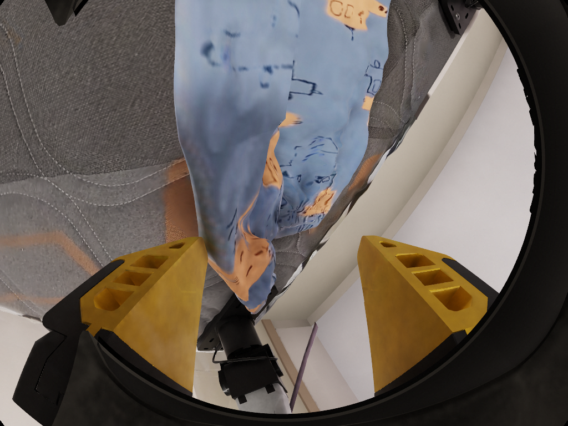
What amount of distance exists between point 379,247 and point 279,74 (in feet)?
0.279

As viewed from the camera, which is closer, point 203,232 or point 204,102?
point 204,102

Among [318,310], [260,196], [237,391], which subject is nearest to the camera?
[260,196]

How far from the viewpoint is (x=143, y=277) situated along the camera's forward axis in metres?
0.066

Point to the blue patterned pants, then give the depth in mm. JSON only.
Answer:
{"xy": [289, 98], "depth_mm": 212}

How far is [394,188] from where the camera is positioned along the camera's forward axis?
1.308m

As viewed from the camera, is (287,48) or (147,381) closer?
(147,381)

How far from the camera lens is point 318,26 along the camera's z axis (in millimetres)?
174

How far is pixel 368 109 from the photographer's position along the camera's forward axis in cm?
25.7

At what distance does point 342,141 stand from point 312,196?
0.242 ft

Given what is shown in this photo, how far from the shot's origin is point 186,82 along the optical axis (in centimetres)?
6.2

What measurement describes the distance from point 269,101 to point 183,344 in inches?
4.11

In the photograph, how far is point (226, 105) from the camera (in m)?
0.078

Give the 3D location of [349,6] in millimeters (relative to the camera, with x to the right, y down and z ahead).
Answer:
(63, -201, 169)

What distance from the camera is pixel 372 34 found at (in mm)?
196

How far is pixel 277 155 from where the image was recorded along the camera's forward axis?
9.68 inches

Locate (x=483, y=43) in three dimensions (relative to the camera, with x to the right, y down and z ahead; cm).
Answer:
(134.6, -114.4, 94.4)

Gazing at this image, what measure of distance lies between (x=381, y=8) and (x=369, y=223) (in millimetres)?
1304
